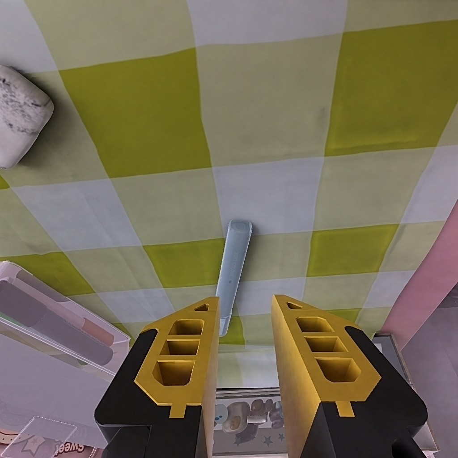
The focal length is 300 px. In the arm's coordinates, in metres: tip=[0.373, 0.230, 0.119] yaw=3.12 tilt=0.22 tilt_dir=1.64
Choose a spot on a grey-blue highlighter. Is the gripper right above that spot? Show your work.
Grey-blue highlighter: at (231, 278)
Going straight down, the gripper lands at: (240, 210)
Error right in the picture: about -0.005 m
Error up in the picture: about -0.055 m
Picture right, in the arm's axes = (cos(yaw), sin(yaw)) = (cos(3.12), sin(3.12)) = (-1.000, 0.022)
Picture up, in the arm's axes = (-sin(yaw), cos(yaw)) = (-0.022, -1.000)
Move = error right * picture right + error up * picture up = -0.005 * (-1.000, 0.022) + (-0.055) * (-0.022, -1.000) = (0.006, 0.055) m
New position = tip + move = (0.373, 0.230) + (0.006, 0.055) = (0.379, 0.285) m
Distance to move = sqrt(0.006^2 + 0.055^2) = 0.055 m
Lined up (within 0.02 m)? 0.055 >= 0.02, so no
